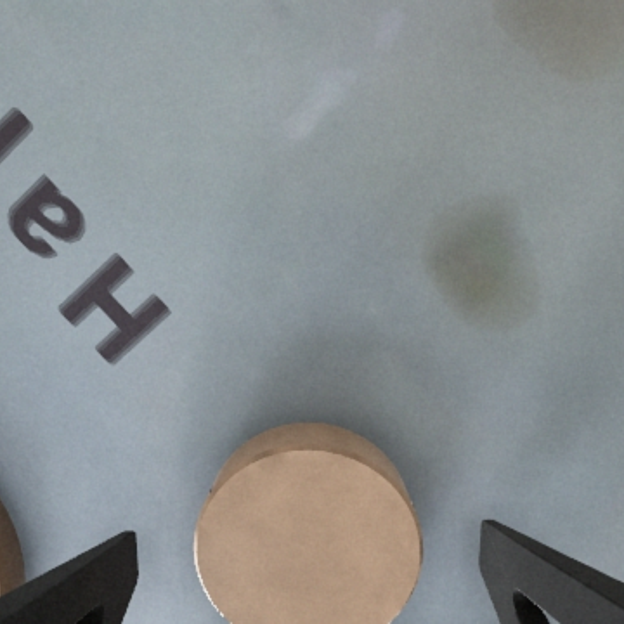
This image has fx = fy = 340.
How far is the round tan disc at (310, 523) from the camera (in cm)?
8.2
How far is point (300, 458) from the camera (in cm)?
8.1
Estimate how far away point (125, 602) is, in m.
0.08
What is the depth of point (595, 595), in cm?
5.4
